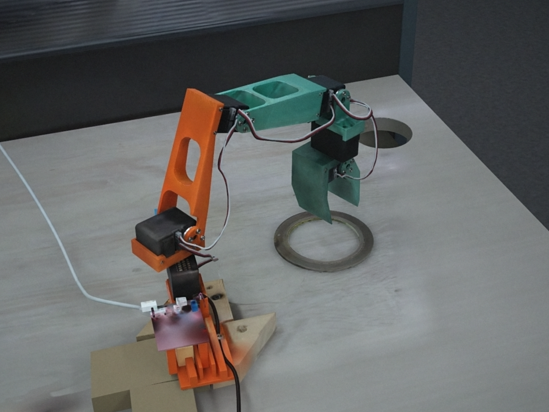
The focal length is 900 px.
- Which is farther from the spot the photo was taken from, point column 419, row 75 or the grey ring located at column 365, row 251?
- point column 419, row 75
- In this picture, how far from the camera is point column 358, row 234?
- 957 millimeters
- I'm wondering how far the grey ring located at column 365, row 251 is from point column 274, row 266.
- 96 millimeters
